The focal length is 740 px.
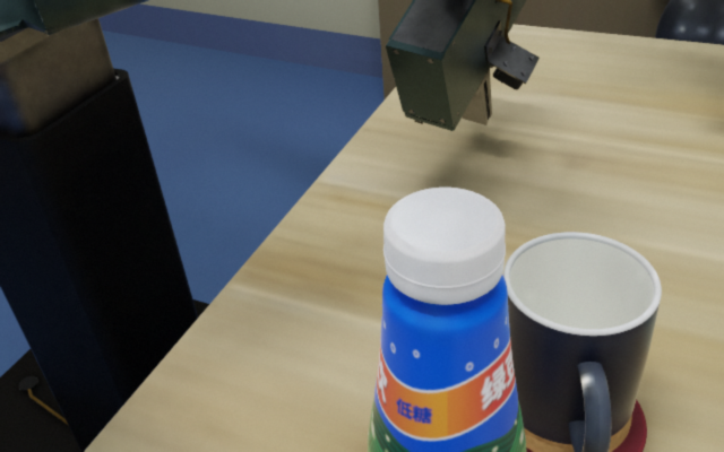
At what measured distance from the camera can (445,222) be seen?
0.815 feet

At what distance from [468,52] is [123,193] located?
14.68 inches

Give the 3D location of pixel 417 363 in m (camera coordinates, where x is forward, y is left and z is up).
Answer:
(0.263, -0.020, -0.049)

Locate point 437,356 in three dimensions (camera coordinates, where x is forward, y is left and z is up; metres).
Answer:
(0.258, -0.026, -0.045)

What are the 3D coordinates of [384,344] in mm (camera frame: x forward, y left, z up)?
(277, -8, -44)

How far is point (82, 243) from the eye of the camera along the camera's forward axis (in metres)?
0.688

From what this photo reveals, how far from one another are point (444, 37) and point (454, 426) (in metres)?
0.313

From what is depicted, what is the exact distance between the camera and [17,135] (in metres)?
0.622

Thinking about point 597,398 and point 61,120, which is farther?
point 61,120

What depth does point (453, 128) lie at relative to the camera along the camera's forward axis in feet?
1.872

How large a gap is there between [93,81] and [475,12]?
355 mm

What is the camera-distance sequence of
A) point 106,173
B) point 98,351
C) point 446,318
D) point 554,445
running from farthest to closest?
point 98,351
point 106,173
point 554,445
point 446,318

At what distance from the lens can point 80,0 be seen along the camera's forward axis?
32.6 centimetres

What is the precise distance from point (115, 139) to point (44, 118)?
8.1 cm

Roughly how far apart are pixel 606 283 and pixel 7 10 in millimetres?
331

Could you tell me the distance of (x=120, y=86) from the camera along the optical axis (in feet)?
2.275

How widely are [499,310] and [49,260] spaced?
56.0 centimetres

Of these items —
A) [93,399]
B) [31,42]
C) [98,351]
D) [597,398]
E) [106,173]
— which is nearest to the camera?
[597,398]

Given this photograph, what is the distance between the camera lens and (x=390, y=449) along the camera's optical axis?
0.969 feet

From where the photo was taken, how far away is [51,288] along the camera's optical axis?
0.731 m

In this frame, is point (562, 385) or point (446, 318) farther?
point (562, 385)

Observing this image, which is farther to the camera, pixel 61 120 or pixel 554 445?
pixel 61 120

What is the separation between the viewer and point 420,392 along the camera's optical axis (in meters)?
0.270
